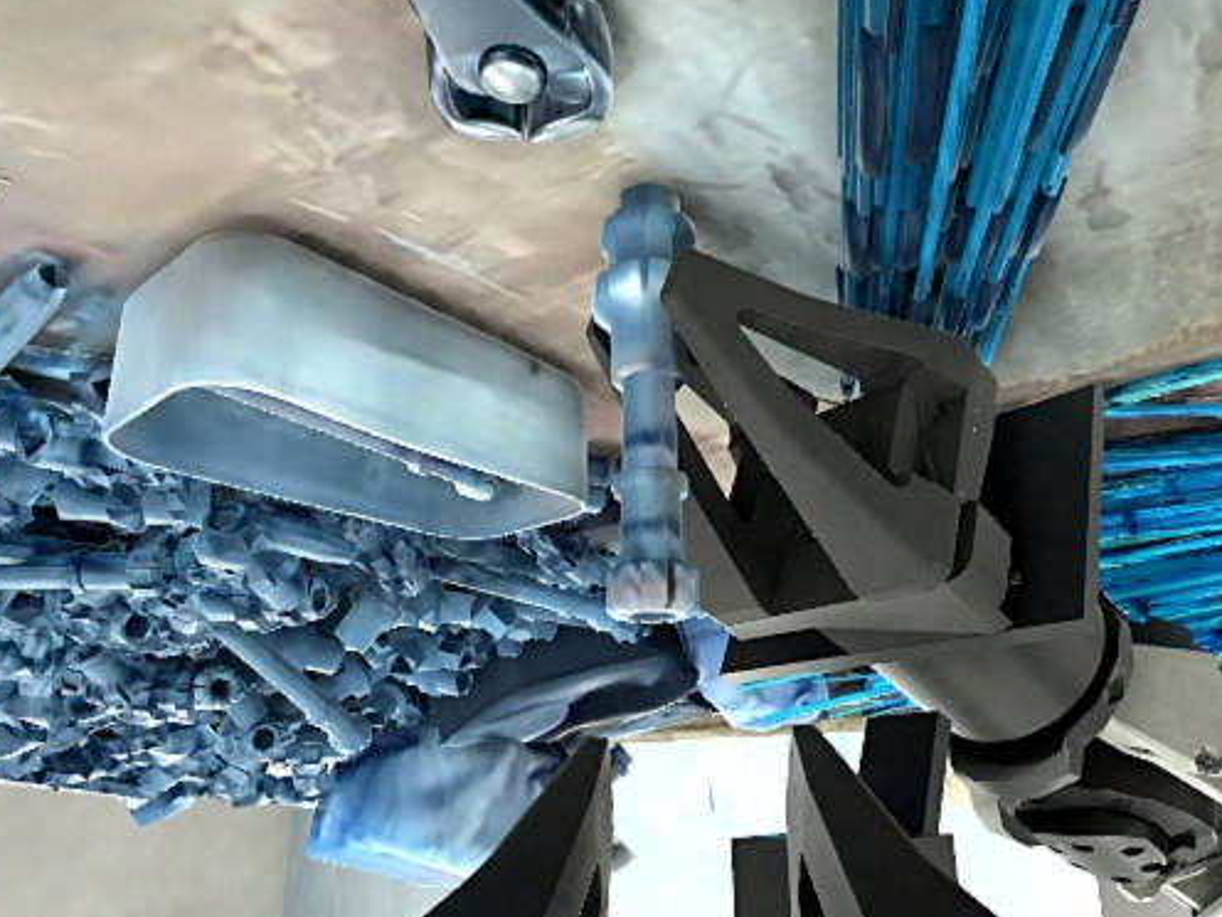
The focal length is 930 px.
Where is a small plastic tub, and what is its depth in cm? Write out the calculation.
Position in the image: (323, 341)
Opposite edges: (120, 328), (585, 444)
Apparent span = sqrt((585 - 120)^2 + (444 - 328)^2) = 479 px
Real span: about 11.6 cm
Depth = focal length * real span / apparent span = 930 * 11.6 / 479 = 22.5 cm
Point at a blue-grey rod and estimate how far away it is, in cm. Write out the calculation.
Position in the image: (649, 499)
Opposite edges: (652, 370), (652, 623)
Apparent span = 623 - 370 = 253 px
Real span: about 4.9 cm
Depth = focal length * real span / apparent span = 930 * 4.9 / 253 = 18.0 cm
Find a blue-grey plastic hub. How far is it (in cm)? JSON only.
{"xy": [622, 294], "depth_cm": 18.2}
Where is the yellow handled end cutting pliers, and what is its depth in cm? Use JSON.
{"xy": [506, 13], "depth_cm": 13.4}
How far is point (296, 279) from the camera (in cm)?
20.2
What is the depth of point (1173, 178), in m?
0.20
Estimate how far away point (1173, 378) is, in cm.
28.2
